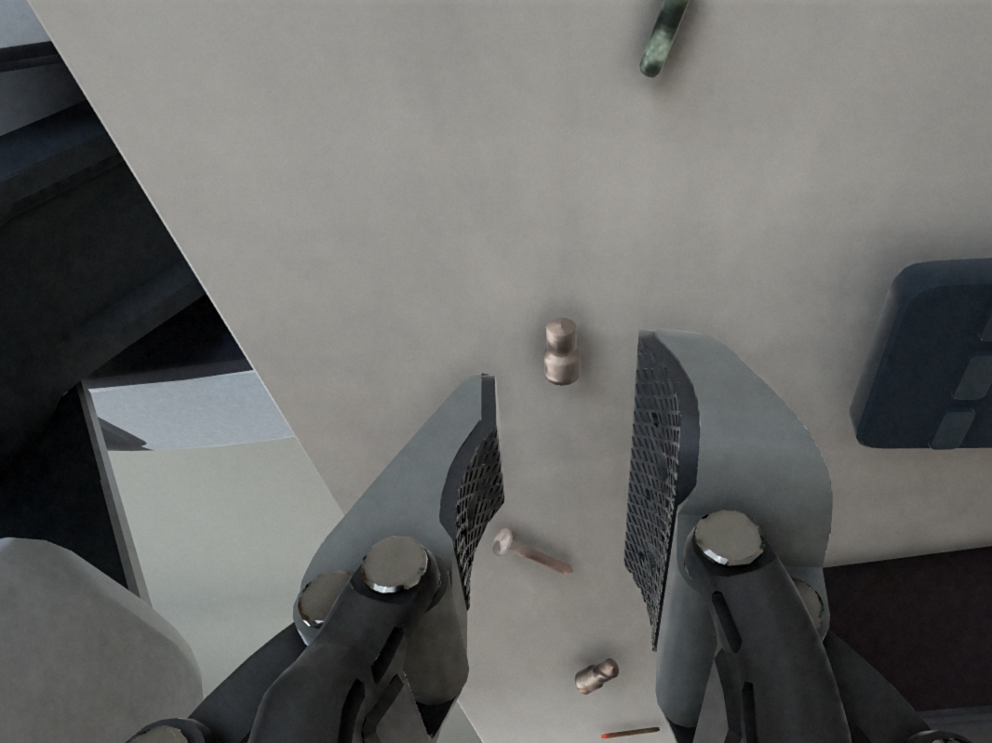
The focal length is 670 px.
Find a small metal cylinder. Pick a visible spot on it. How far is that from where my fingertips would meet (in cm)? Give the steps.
Where the fingertips would meet: pixel (566, 385), depth ~ 13.3 cm
Small metal cylinder: pixel (560, 360), depth ~ 13.8 cm
Ahead = object depth - fingertip depth = 13.8 - 13.3 = 0.5 cm
Right of the fingertips ~ -0.1 cm
Down from the fingertips ~ -0.5 cm
Total distance = sqrt(ahead**2 + right**2 + down**2) = sqrt(0.5**2 + (-0.1)**2 + (-0.5)**2) = 0.7 cm
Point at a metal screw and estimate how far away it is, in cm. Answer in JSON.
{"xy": [503, 546], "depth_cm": 18.7}
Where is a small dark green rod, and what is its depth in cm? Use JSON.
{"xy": [657, 49], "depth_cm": 10.2}
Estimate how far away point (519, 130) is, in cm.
11.5
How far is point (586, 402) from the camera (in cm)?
15.8
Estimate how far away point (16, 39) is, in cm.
46.7
